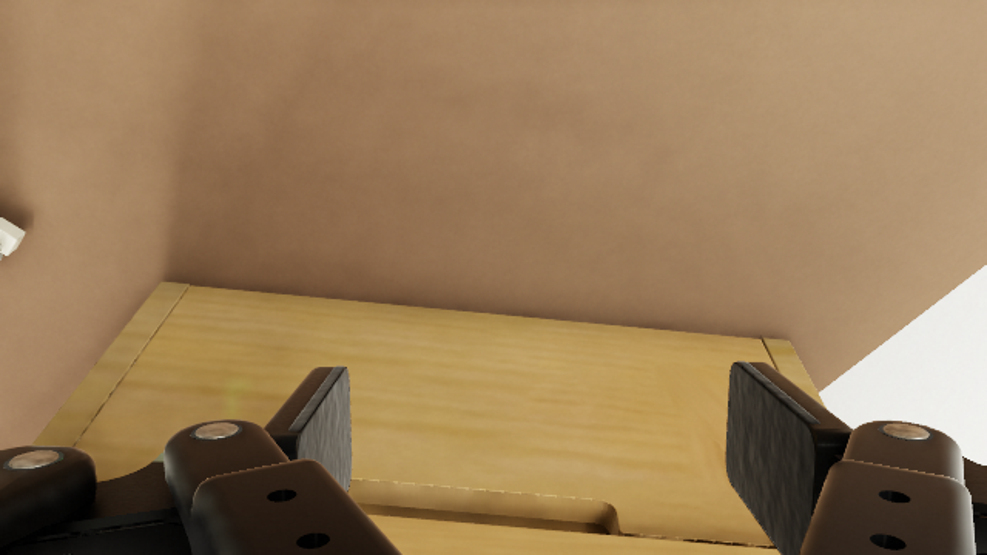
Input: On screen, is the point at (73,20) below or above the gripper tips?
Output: Above.
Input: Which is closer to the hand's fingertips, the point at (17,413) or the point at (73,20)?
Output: The point at (73,20).
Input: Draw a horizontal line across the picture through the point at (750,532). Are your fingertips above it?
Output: Yes.
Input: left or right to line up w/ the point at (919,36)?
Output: Right.
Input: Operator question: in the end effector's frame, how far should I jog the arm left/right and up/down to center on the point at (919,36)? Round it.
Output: Right: 18 cm, then up: 10 cm.
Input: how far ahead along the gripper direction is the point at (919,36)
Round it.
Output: 22 cm.
